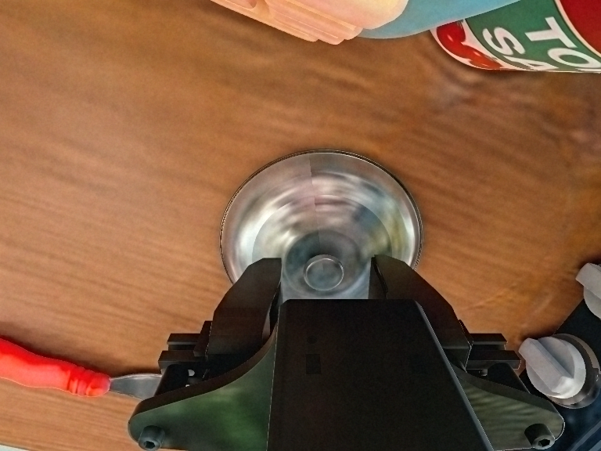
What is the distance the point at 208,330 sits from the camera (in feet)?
0.34

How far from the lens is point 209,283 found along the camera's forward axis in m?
0.17

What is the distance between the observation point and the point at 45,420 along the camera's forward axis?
0.21 metres

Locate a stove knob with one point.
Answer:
(546, 369)

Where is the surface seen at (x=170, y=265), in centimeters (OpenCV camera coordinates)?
(-6.3, 1.9, 16.7)

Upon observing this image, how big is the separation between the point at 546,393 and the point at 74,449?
11.24 inches

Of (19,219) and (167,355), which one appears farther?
(19,219)

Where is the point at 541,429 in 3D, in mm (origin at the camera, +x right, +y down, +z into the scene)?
(55, 47, 79)

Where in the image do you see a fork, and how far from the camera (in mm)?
[31, 369], 175 mm

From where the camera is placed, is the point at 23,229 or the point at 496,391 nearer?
the point at 496,391

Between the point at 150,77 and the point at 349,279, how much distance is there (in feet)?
0.38

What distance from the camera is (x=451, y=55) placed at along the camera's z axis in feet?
0.41

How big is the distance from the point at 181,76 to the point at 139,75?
0.053 ft

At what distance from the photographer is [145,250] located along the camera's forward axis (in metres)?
0.16

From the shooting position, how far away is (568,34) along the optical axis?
67 millimetres

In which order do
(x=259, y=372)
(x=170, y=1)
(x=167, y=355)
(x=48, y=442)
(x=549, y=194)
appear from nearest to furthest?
(x=259, y=372) < (x=167, y=355) < (x=170, y=1) < (x=549, y=194) < (x=48, y=442)

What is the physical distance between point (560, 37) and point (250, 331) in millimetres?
96

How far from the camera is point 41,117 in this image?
13.7 cm

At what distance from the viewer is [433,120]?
0.455 ft
